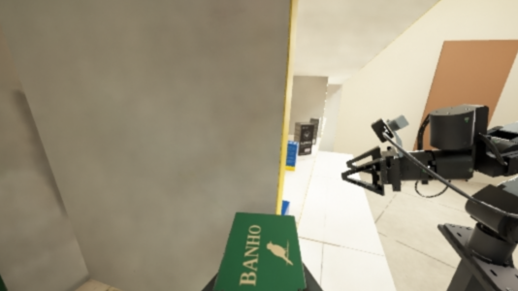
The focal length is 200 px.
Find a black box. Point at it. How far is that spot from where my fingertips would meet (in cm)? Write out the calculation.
Where the fingertips would meet: pixel (263, 272), depth ~ 8.9 cm
Black box: pixel (306, 138), depth ~ 67.4 cm
Forward = object depth - fingertip depth = 67.4 - 8.9 = 58.5 cm
Right of the fingertips ~ 10.8 cm
Down from the fingertips ~ -12.1 cm
Distance = sqrt(forward**2 + right**2 + down**2) = sqrt(58.5**2 + 10.8**2 + (-12.1)**2) = 60.7 cm
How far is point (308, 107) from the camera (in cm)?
95.2
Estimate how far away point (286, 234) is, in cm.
9.1
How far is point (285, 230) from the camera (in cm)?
9.3
